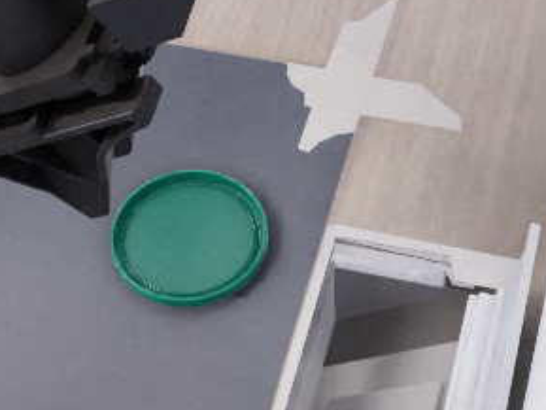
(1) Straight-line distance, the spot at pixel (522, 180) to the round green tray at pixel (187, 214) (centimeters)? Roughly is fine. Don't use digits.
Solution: Twenty centimetres
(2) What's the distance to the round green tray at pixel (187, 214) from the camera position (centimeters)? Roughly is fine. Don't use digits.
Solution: Seventy-six centimetres
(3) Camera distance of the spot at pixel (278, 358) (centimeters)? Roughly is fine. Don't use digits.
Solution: Seventy-one centimetres
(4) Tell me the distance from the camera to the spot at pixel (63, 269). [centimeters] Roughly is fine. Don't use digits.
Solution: Seventy-five centimetres
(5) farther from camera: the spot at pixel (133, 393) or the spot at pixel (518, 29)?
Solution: The spot at pixel (518, 29)
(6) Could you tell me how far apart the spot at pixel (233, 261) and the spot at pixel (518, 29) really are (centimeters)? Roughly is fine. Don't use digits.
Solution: Twenty-five centimetres
